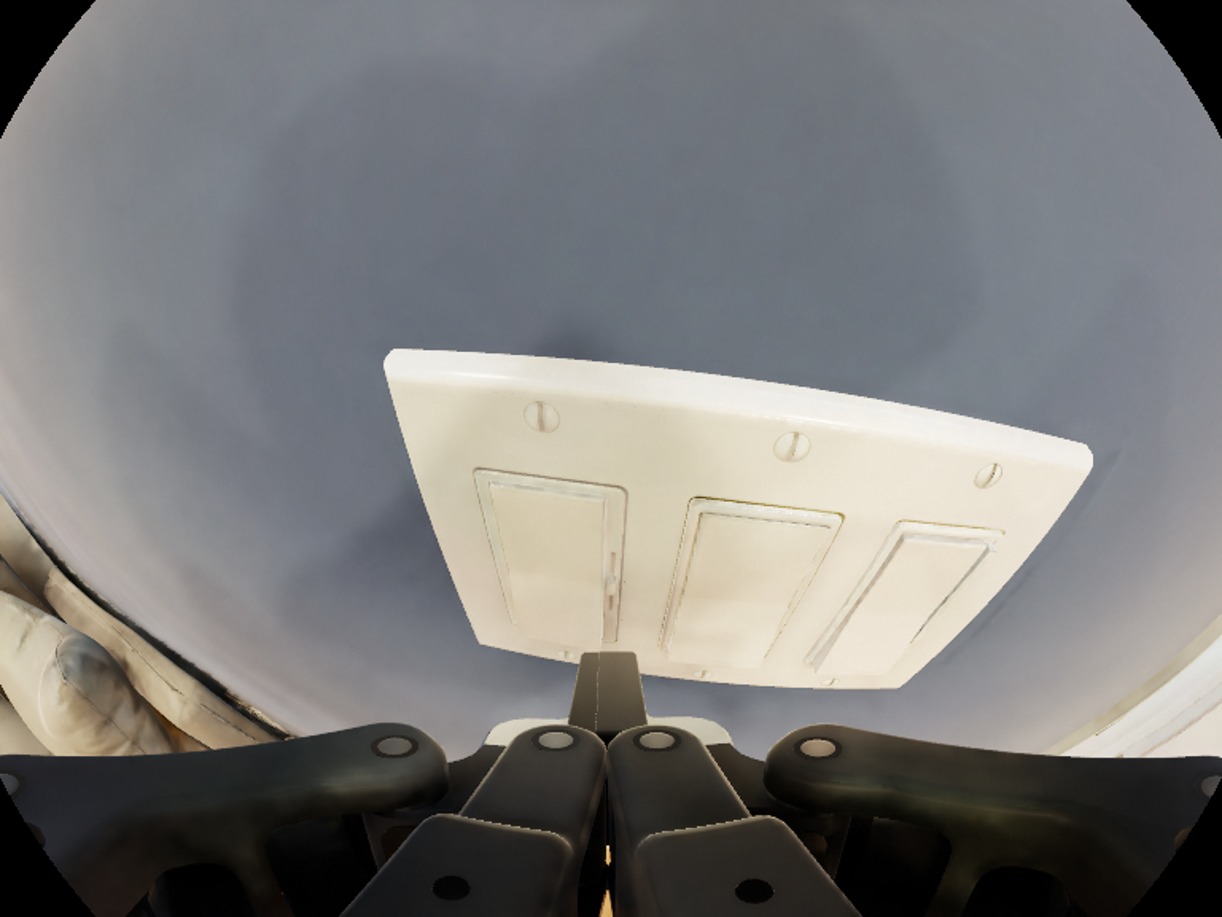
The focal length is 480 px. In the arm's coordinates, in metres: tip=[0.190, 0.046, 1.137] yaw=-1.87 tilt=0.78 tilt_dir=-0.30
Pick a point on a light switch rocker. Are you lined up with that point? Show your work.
Light switch rocker: at (551, 522)
Where the gripper would land, going straight down: (606, 856)
Error right in the picture ≈ -0.013 m
Error up in the picture ≈ 0.032 m
Picture right, in the arm's axes = (cos(yaw), sin(yaw)) = (cos(-1.87), sin(-1.87)) = (-0.295, -0.956)
Picture up, in the arm's axes = (-sin(yaw), cos(yaw)) = (0.956, -0.295)
Move = error right · picture right + error up · picture up = -0.013 · (-0.295, -0.956) + 0.032 · (0.956, -0.295) = (0.034, 0.003) m
Target = tip + move = (0.190, 0.046) + (0.034, 0.003) = (0.224, 0.049) m
Distance to move = √(0.034² + 0.003²) = 0.034 m
Lined up (within 0.02 m)? 0.034 ≥ 0.02, so no
